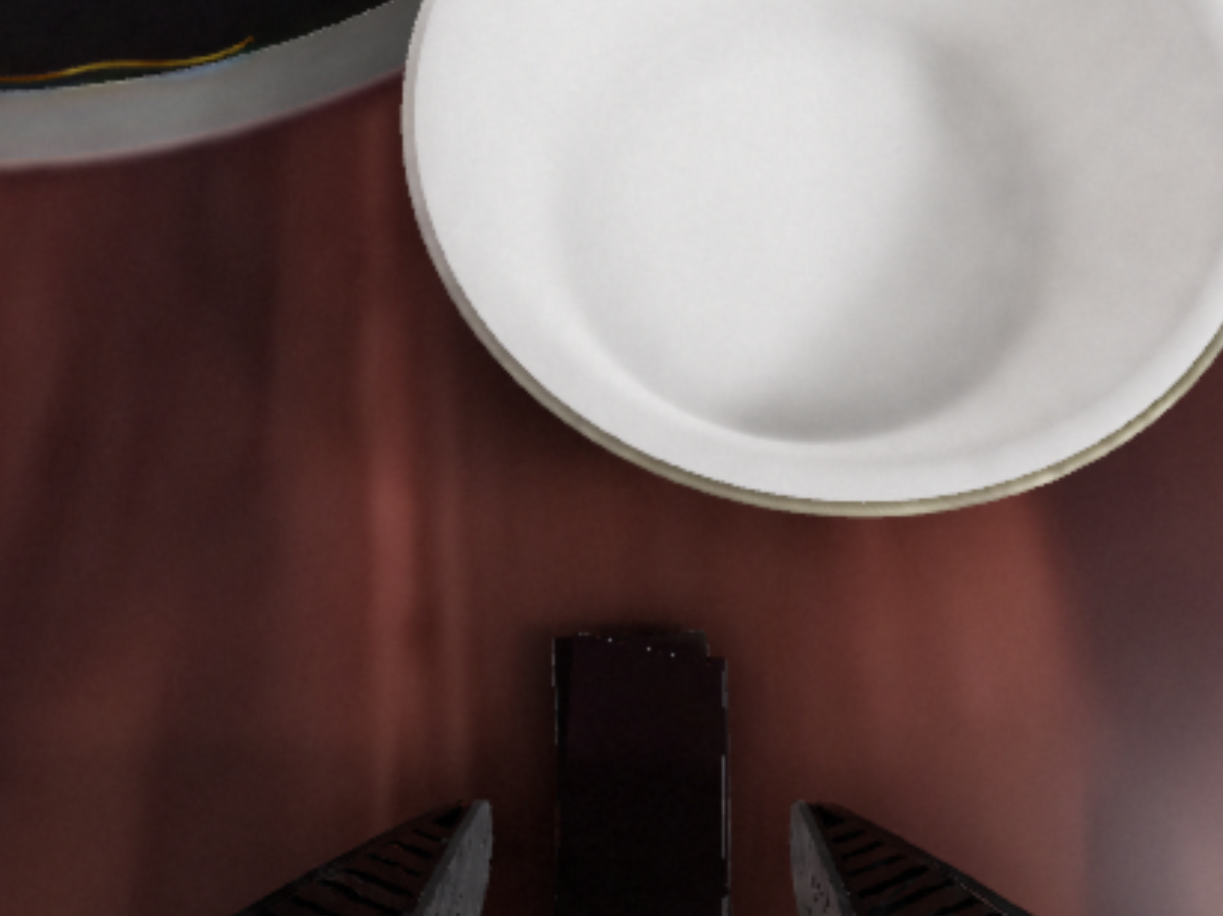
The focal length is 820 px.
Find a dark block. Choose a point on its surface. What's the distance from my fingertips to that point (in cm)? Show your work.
Where the fingertips would meet: at (641, 818), depth: about 11.0 cm
Dark block: at (562, 687), depth: about 12.2 cm
Ahead = object depth - fingertip depth = 12.2 - 11.0 = 1.2 cm
Right of the fingertips: about -1.2 cm
Down from the fingertips: about -1.4 cm
Distance = sqrt(ahead^2 + right^2 + down^2) = sqrt(1.2^2 + (-1.2)^2 + (-1.4)^2) = 2.2 cm
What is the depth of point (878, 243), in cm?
13.8
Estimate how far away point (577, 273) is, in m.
0.131
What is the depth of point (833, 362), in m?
0.132
